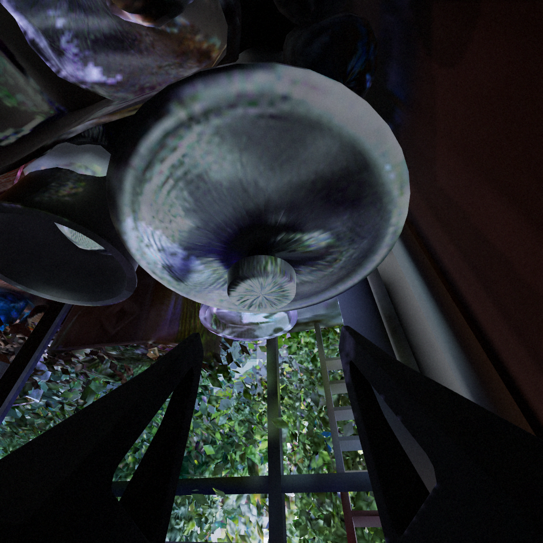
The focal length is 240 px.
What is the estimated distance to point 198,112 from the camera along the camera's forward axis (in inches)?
4.12

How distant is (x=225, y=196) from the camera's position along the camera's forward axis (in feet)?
0.408

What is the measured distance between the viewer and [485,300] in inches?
7.20

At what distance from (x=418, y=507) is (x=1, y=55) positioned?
524mm

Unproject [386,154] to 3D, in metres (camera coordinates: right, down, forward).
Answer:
(0.057, -0.058, 0.120)

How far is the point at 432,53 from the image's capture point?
184 millimetres

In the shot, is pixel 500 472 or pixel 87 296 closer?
pixel 500 472

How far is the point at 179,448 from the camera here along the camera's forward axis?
86 millimetres

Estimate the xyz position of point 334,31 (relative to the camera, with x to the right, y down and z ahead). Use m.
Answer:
(0.044, -0.167, 0.169)

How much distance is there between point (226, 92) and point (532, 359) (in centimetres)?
22.6

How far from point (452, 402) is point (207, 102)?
0.130 m

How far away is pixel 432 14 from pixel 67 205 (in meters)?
0.375

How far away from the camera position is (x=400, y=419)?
2.44 inches

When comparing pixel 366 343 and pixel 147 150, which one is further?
pixel 147 150

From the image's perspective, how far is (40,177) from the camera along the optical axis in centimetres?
28.8

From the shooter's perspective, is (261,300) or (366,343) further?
(261,300)

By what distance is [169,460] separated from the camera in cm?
8.2
